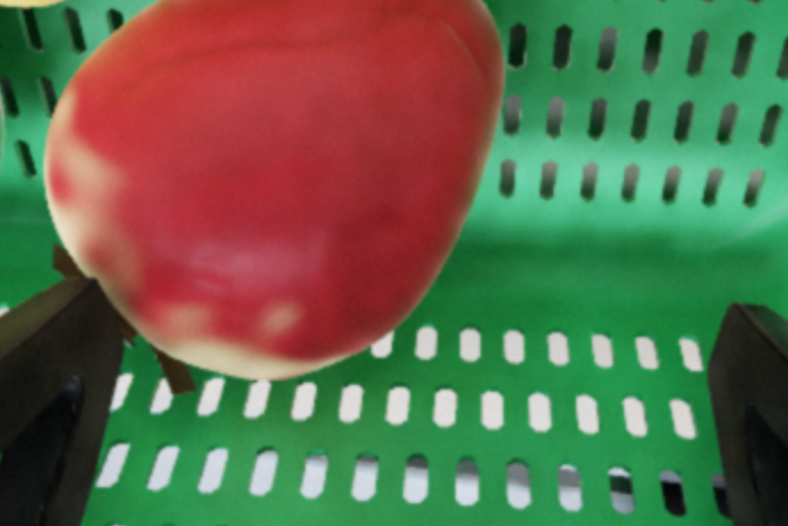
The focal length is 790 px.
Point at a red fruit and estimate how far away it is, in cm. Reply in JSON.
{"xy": [315, 119], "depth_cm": 8.4}
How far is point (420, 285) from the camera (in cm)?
10.0
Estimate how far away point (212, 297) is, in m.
0.088
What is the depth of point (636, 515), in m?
0.110
